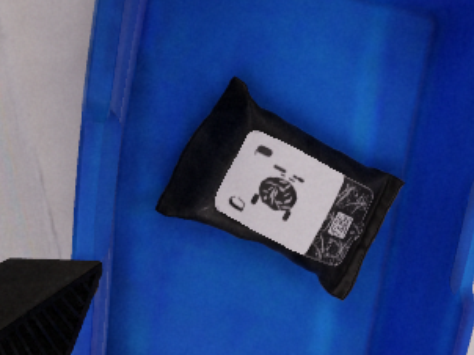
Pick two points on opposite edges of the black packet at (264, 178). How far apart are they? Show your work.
Actual size ≈ 13.2 cm
Opposite edges: (188, 140), (376, 235)
Apparent size = √((376 − 188)² + (235 − 140)²) = 211 px
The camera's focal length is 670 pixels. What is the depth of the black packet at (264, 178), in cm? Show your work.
Distance from the camera = focal length × actual size ÷ apparent size = 670 × 13.2 ÷ 211 = 41.9 cm
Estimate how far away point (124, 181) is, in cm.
40.6
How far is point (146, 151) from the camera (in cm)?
40.6
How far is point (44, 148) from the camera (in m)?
0.389
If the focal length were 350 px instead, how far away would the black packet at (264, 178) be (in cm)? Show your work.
Distance from the camera = focal length × actual size ÷ apparent size = 350 × 13.2 ÷ 211 = 21.9 cm
